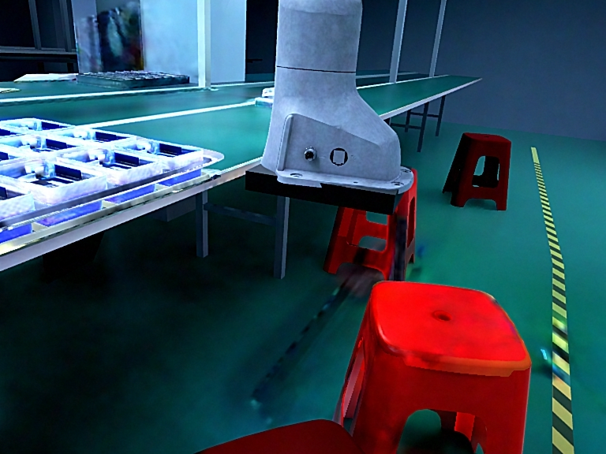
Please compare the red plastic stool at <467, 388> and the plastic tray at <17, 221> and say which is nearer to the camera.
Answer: the plastic tray
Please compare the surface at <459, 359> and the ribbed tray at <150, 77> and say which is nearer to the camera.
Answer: the surface at <459, 359>
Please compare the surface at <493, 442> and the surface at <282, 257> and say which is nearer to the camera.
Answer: the surface at <493, 442>
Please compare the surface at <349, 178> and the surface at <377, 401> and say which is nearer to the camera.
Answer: the surface at <349, 178>
